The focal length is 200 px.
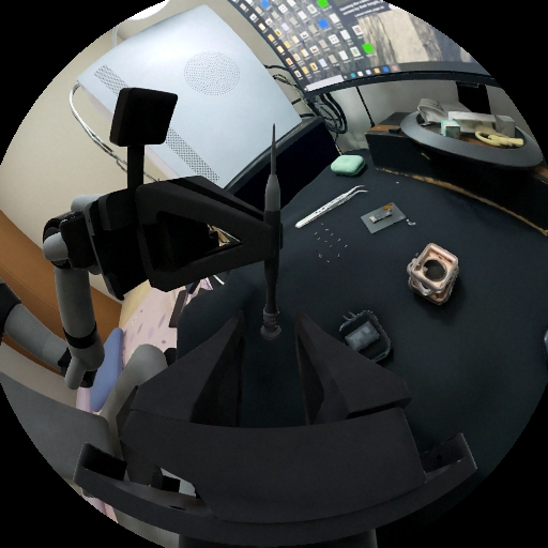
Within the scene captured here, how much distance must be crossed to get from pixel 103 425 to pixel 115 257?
1.429 ft

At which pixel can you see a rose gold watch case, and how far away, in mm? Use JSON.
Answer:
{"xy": [421, 270], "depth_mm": 135}

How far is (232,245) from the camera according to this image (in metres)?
0.115

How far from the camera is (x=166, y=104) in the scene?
3.58 inches

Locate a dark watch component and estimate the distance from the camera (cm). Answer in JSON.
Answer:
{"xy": [350, 325], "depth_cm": 16.4}

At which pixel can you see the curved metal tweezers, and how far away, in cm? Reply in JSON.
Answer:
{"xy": [316, 214], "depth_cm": 28.2}

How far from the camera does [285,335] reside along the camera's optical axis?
220mm

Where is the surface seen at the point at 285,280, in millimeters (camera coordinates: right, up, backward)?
(14, -9, -254)

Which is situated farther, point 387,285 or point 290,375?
point 290,375

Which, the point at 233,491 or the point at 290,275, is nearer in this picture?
the point at 233,491

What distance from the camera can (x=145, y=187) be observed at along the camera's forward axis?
8.4 cm

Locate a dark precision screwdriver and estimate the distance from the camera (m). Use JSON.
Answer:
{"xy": [274, 203], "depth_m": 0.085}

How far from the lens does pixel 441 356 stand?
11.5 centimetres

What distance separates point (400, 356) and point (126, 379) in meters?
0.532

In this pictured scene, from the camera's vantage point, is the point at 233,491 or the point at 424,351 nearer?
the point at 233,491

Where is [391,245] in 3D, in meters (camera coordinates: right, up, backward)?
(0.128, 0.031, -0.195)

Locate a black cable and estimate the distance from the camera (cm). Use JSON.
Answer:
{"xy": [331, 99], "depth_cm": 26.0}

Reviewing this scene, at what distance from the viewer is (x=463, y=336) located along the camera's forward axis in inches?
4.32

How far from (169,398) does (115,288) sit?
0.316ft

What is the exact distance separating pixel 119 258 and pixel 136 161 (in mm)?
71

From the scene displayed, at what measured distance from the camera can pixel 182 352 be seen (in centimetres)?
33.5

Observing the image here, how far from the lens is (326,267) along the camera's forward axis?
0.755 ft
